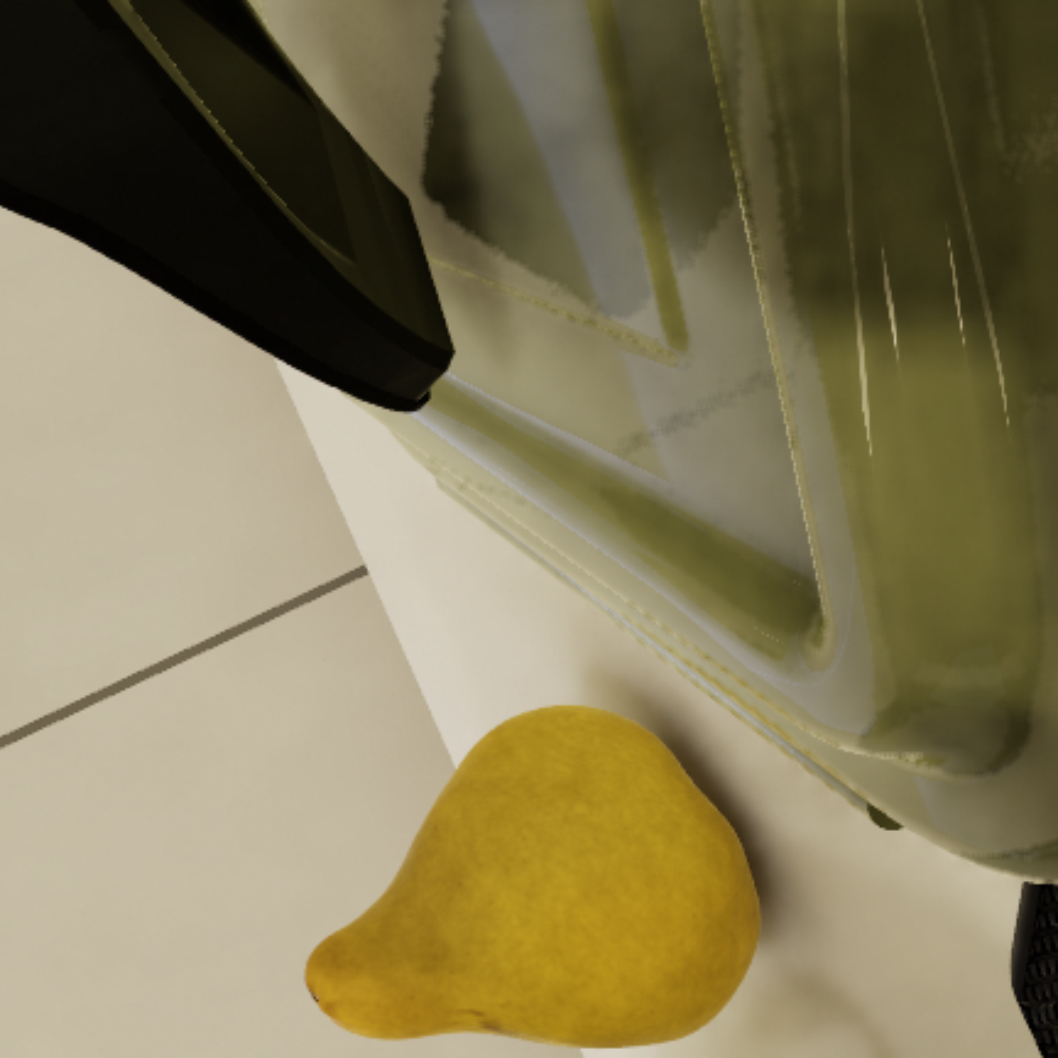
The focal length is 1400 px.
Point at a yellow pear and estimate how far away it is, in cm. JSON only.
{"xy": [488, 924], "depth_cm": 27.2}
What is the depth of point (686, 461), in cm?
9.4
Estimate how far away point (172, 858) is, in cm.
55.1
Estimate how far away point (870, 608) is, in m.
0.07
